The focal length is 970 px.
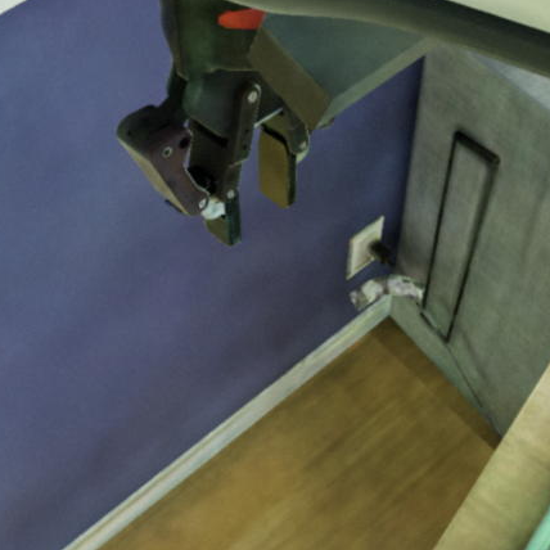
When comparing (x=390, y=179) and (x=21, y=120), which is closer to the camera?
(x=21, y=120)

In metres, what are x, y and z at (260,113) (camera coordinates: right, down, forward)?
(-0.007, -0.077, 0.461)

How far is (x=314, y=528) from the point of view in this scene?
1.699m

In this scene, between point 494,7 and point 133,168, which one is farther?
point 133,168

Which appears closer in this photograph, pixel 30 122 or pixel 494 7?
pixel 494 7

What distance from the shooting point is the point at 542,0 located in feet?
0.645

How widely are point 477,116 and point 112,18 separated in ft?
1.953

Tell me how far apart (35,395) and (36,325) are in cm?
13.9

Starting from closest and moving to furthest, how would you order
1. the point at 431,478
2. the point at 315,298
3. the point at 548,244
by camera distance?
1. the point at 548,244
2. the point at 315,298
3. the point at 431,478

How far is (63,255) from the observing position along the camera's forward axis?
3.441 ft

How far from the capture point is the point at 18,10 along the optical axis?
2.551 feet

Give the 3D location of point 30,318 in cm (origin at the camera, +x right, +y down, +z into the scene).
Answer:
(-27.4, 4.8, 108.6)

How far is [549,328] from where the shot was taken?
1441 millimetres

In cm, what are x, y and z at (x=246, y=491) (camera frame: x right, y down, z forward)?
(-5.1, 38.1, 173.4)

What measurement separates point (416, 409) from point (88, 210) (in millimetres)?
971

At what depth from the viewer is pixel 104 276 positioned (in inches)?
44.67

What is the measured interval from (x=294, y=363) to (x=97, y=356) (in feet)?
1.903

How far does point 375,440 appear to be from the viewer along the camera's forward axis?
1.786 metres

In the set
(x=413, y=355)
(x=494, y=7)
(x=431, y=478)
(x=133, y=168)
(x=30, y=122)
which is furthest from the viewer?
(x=413, y=355)

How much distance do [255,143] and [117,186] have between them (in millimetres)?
207

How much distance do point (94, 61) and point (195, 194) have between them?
0.468m

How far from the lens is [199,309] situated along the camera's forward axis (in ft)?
4.457

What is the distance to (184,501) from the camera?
1.724 metres
